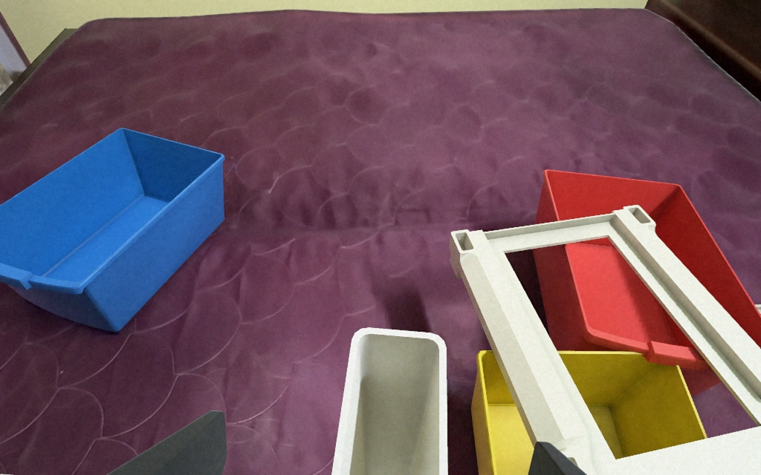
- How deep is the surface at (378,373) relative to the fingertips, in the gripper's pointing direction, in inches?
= 0.6
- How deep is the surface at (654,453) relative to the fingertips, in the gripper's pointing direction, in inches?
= 10.2
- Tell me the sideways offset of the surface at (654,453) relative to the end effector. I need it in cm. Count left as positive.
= -24.7
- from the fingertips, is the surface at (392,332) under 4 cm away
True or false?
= true
